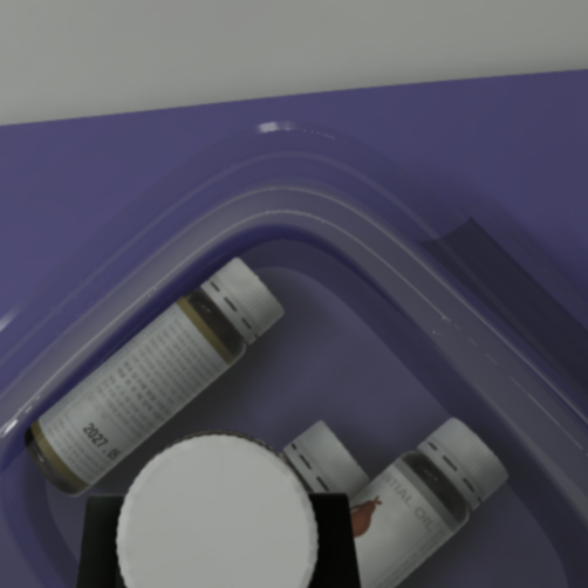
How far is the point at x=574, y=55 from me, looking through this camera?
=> 27.8 centimeters
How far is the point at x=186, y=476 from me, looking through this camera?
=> 9.4 centimeters
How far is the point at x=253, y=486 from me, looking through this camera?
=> 9.4 centimeters
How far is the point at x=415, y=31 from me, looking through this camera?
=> 27.5 centimeters
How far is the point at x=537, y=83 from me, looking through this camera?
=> 27.3 centimeters
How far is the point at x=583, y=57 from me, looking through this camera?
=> 27.8 centimeters
